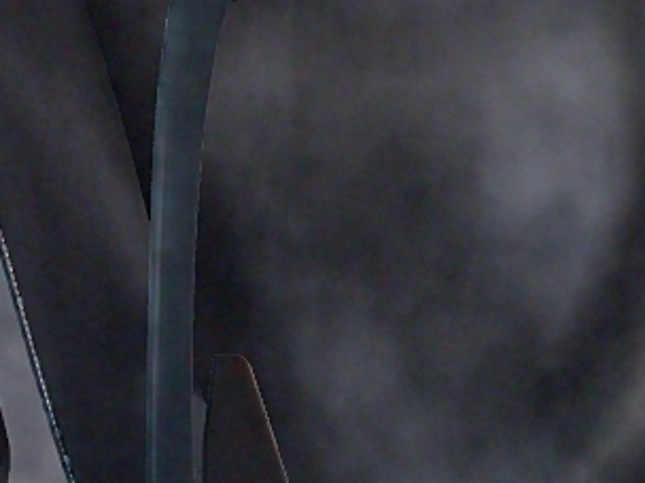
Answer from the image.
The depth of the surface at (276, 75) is 7.9 in.
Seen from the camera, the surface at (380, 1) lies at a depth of 7.7 in.
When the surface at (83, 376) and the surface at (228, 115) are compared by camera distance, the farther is the surface at (228, 115).
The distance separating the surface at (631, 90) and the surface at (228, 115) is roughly 3.0 in.
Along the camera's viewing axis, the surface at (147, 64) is 8.0 in out.
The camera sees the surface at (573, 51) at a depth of 7.6 in.
